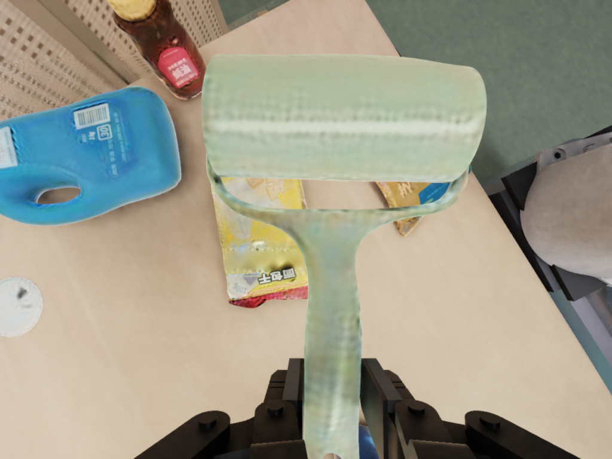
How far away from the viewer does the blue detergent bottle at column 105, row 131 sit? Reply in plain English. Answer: The blue detergent bottle at column 105, row 131 is at a depth of 28.5 cm.
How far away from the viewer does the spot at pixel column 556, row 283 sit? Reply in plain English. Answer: The spot at pixel column 556, row 283 is at a depth of 34.8 cm.
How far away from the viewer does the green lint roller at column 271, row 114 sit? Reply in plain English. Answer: The green lint roller at column 271, row 114 is at a depth of 9.9 cm.
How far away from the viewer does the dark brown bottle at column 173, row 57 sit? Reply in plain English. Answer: The dark brown bottle at column 173, row 57 is at a depth of 29.9 cm.
